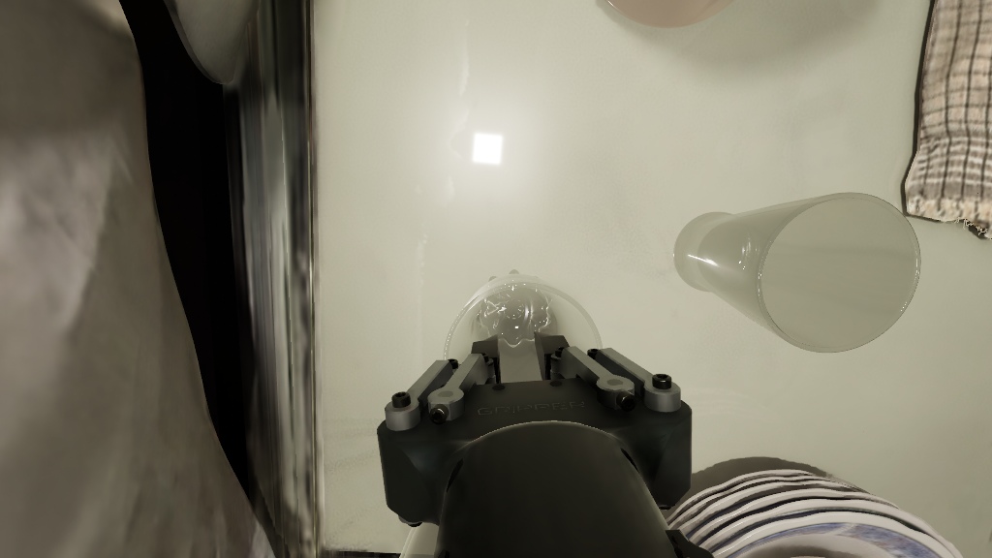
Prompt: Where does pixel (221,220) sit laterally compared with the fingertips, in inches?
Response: 9.3 left

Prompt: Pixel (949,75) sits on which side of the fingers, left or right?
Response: right

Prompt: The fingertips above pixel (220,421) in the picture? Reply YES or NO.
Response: YES

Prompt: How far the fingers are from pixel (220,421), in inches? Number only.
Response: 11.8

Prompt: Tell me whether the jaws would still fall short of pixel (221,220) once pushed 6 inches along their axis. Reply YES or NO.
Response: NO

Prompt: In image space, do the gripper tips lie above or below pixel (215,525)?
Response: above

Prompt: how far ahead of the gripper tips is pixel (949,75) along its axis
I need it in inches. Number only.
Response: 2.2

